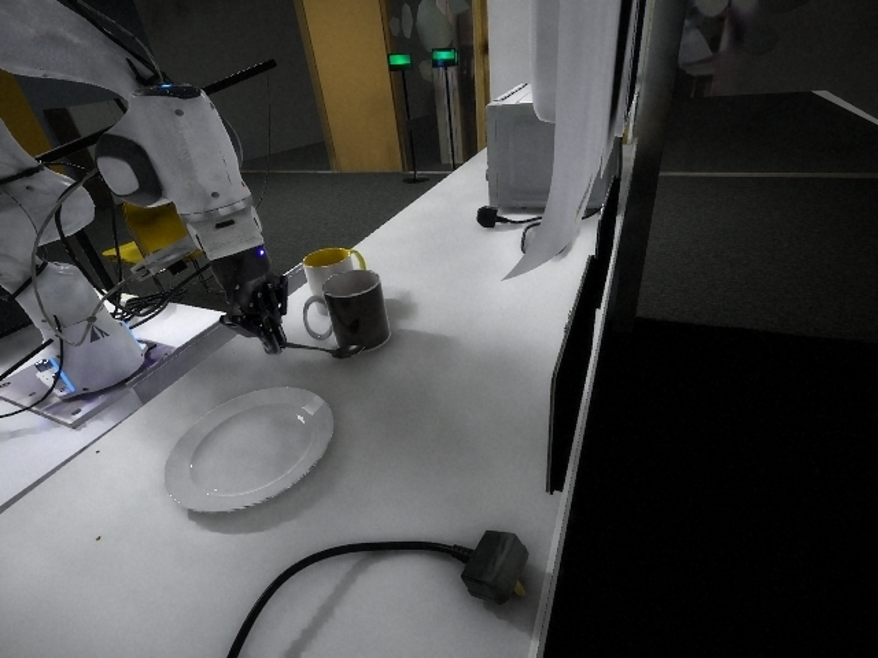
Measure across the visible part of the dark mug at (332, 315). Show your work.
True span ≈ 12.5 cm
Endpoints: (303, 321), (385, 306)
Apparent span = √((385 − 303)² + (321 − 306)²) = 83 px
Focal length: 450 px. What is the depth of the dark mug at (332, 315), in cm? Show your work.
Distance = focal length × true span / apparent span = 450 × 12.5 / 83 = 67.8 cm
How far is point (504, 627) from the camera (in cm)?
34.6
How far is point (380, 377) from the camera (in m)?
0.625
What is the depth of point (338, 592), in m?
0.381
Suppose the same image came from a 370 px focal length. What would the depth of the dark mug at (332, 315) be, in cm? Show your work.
Distance = focal length × true span / apparent span = 370 × 12.5 / 83 = 55.7 cm
